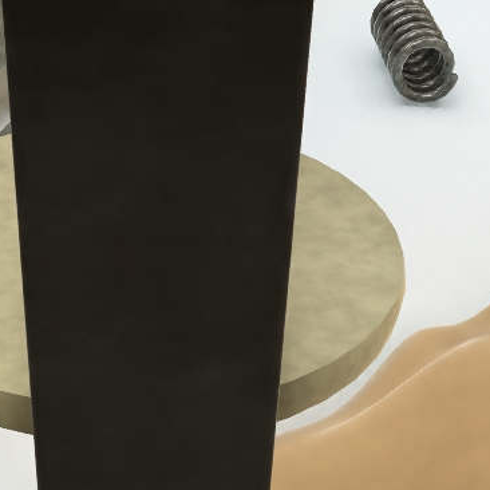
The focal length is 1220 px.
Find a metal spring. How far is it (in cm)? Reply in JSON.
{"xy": [415, 38], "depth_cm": 46.2}
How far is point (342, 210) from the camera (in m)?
0.158
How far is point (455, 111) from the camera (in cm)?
46.0
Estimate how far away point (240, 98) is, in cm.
9.4
